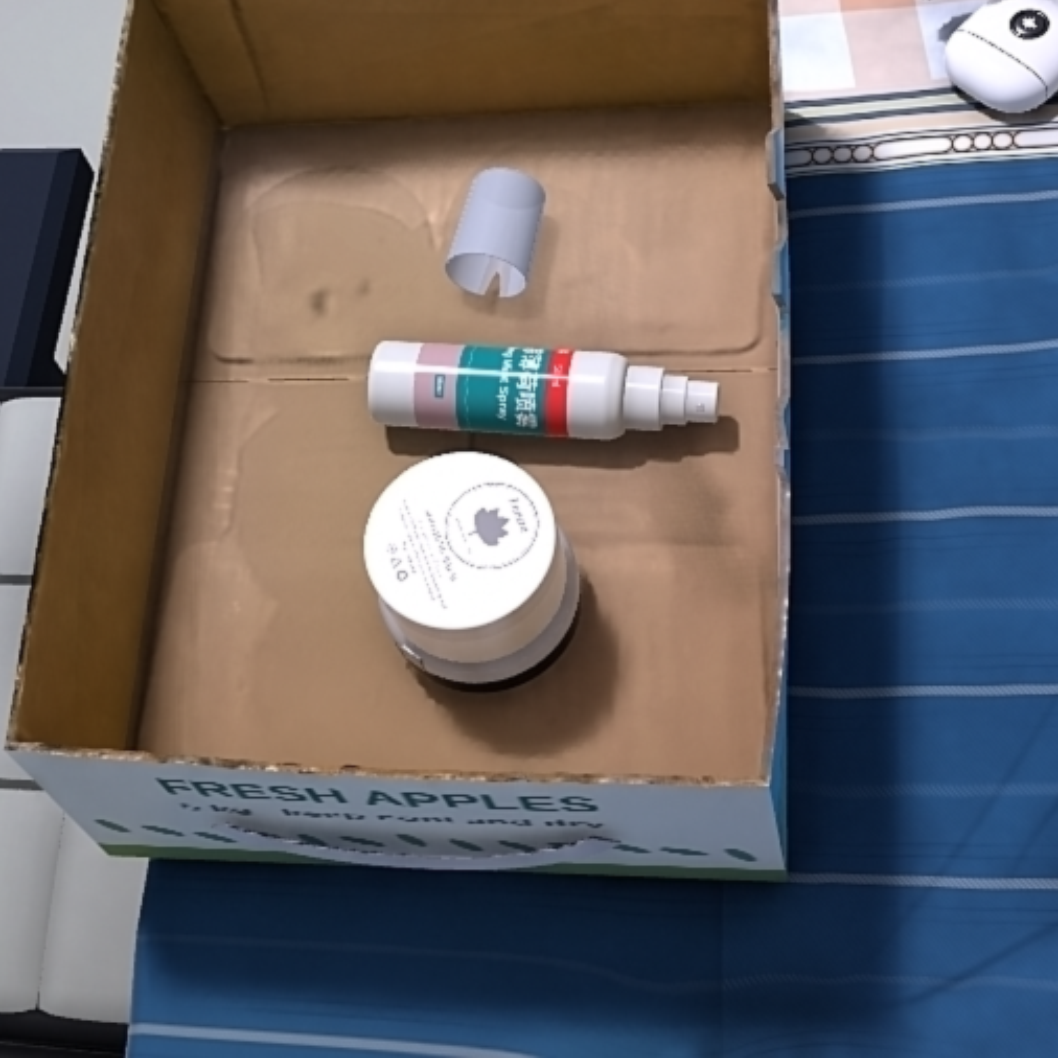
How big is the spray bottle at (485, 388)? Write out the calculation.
True span: about 9.9 cm
Edges: (368, 382), (622, 396)
Span in pixels = sqrt((622 - 368)^2 + (396 - 382)^2) = 254 px
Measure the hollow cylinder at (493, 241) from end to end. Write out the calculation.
True span: about 5.3 cm
Edges: (482, 294), (509, 169)
Span in pixels = sqrt((509 - 482)^2 + (294 - 169)^2) = 128 px
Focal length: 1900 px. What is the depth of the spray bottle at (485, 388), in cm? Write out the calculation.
Depth = focal length * true span / span in pixels = 1900 * 9.9 / 254 = 74.1 cm
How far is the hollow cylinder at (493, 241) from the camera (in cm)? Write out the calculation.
Depth = focal length * true span / span in pixels = 1900 * 5.3 / 128 = 78.7 cm
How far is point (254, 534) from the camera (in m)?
0.773
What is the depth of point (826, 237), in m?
0.776
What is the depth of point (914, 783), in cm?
67.2
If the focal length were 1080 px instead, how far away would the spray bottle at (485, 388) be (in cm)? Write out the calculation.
Depth = focal length * true span / span in pixels = 1080 * 9.9 / 254 = 42.1 cm
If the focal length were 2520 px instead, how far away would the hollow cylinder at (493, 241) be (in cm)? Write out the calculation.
Depth = focal length * true span / span in pixels = 2520 * 5.3 / 128 = 104.3 cm
